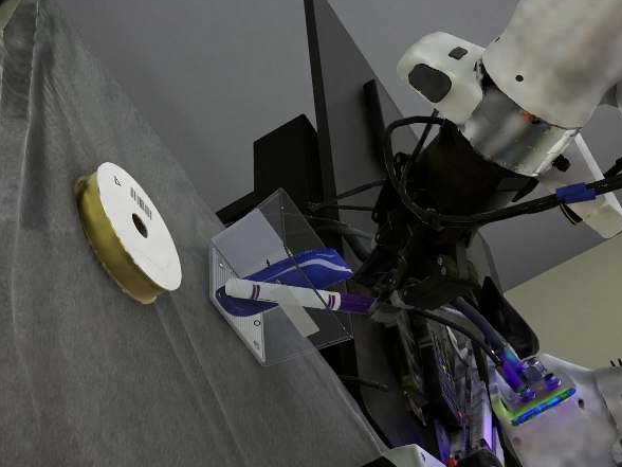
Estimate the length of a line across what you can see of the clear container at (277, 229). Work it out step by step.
Physical size ≈ 12.3 cm
Edges: (232, 224), (322, 348)
Size in the image = √((322 - 232)² + (348 - 224)²) = 153 px
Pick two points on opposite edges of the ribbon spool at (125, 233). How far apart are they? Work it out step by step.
Physical size ≈ 9.3 cm
Edges: (91, 174), (161, 293)
Size in the image = √((161 - 91)² + (293 - 174)²) = 138 px
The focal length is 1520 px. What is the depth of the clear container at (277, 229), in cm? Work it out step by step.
Distance = focal length × physical size / size in the image = 1520 × 12.3 / 153 = 122.2 cm
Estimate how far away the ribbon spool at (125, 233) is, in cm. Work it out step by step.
Distance = focal length × physical size / size in the image = 1520 × 9.3 / 138 = 102.4 cm
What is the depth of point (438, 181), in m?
1.10
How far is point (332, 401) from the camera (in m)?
1.32
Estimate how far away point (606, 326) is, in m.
3.03
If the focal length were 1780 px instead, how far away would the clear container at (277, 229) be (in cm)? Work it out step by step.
Distance = focal length × physical size / size in the image = 1780 × 12.3 / 153 = 143.1 cm
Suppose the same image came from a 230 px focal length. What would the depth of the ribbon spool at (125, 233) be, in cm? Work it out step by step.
Distance = focal length × physical size / size in the image = 230 × 9.3 / 138 = 15.5 cm
